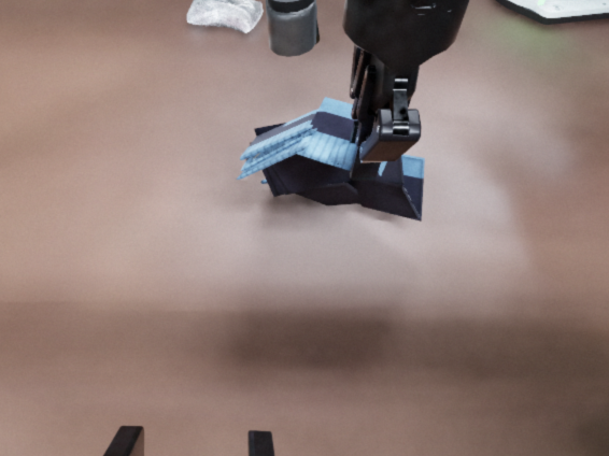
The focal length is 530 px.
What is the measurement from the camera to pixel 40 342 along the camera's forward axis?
543mm

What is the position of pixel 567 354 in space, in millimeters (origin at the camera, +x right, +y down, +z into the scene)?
(274, 137, 612)

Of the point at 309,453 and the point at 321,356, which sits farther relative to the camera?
the point at 321,356

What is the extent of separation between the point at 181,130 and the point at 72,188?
0.586 ft

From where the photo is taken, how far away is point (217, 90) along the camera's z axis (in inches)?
32.39

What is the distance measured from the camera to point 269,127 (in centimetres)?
57.9

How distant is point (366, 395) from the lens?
555mm

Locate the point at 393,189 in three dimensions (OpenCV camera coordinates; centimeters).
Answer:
(8.9, -3.9, 59.3)

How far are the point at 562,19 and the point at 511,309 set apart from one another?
57.6 centimetres

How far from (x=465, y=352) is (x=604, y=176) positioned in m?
0.342

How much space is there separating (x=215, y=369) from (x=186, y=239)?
0.580 feet

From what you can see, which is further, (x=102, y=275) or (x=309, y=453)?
(x=102, y=275)

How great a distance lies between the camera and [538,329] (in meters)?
0.627

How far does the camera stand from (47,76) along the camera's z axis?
2.657 ft

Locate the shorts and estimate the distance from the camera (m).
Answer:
(309, 155), 0.482 m

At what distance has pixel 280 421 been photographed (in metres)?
0.527

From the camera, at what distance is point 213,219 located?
0.672 metres
